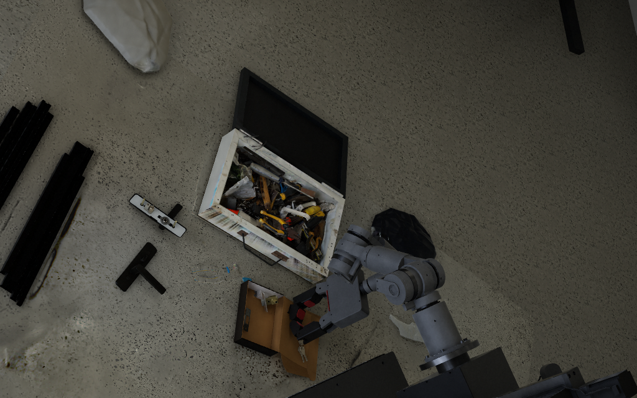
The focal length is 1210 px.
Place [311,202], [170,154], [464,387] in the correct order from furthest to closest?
[311,202] > [170,154] > [464,387]

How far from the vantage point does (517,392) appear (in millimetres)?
2756

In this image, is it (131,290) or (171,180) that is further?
(171,180)

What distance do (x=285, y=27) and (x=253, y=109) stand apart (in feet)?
1.518

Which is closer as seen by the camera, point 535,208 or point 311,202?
point 311,202

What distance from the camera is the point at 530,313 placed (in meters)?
4.649

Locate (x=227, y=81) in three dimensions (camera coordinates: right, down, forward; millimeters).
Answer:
(-306, -397, 4093)

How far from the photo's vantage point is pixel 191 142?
3885 mm

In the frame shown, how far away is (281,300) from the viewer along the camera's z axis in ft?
12.565

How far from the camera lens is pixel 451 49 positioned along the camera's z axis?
195.96 inches

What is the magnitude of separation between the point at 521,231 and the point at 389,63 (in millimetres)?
853

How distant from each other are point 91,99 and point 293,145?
74.3cm

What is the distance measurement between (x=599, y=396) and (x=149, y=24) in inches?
77.12

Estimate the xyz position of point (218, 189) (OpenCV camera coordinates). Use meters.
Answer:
(-0.311, -0.030, 3.768)

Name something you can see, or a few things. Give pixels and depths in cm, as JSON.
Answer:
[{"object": "open cardboard box", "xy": [273, 328], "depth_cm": 380.1}, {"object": "black profiles", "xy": [39, 206], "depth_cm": 340.6}, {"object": "white tool box", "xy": [272, 130], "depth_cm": 406.7}]

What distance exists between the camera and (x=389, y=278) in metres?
3.122

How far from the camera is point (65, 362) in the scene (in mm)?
3293

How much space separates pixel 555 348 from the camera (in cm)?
466.4
